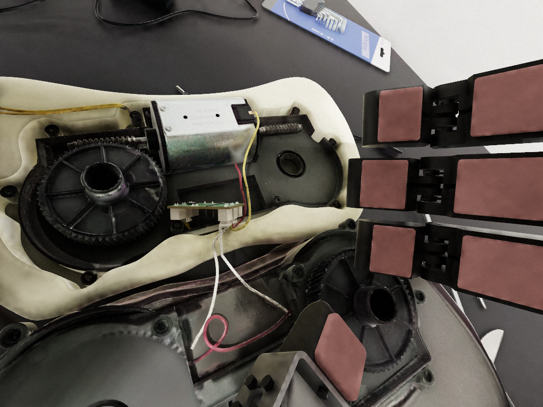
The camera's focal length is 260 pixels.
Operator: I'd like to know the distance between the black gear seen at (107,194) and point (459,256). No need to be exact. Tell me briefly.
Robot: About 18 cm, straight-line.
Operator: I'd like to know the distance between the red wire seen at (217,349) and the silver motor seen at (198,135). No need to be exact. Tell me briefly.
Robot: About 13 cm, straight-line.
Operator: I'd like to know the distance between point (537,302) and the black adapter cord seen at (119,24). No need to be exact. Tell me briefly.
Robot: About 39 cm, straight-line.
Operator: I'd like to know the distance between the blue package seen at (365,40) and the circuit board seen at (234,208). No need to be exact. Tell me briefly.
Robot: About 45 cm, straight-line.
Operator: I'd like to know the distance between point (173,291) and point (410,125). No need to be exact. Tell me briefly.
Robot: About 15 cm, straight-line.
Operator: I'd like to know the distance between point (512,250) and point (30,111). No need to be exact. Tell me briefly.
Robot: About 26 cm, straight-line.
